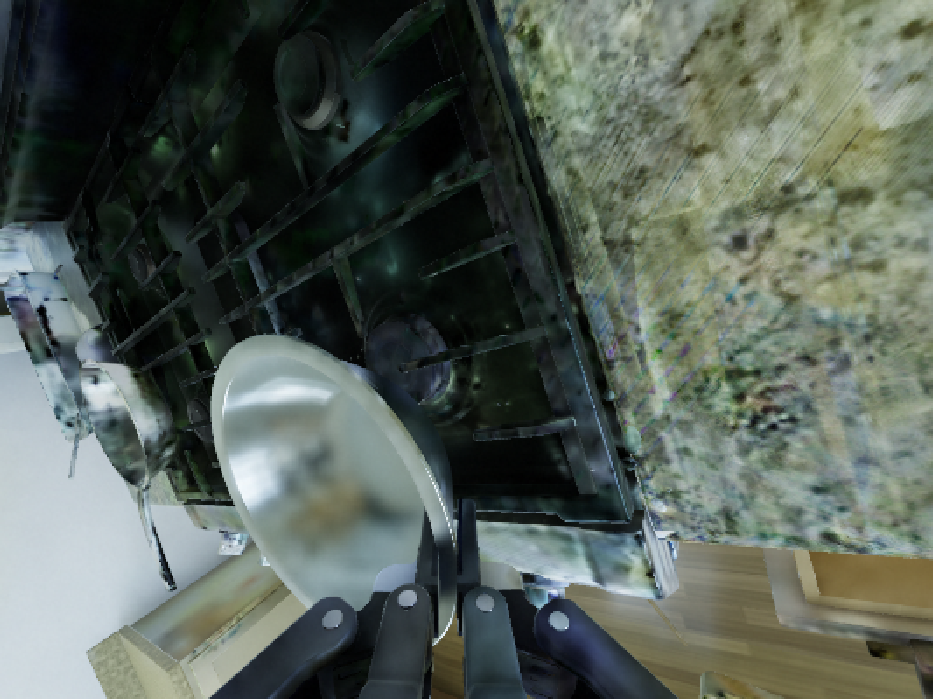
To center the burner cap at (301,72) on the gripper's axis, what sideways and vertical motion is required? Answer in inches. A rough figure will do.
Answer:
Left 5 in; up 9 in.
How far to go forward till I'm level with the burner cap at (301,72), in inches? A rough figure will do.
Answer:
9 in.
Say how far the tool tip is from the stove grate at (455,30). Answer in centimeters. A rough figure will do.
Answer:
25 cm.
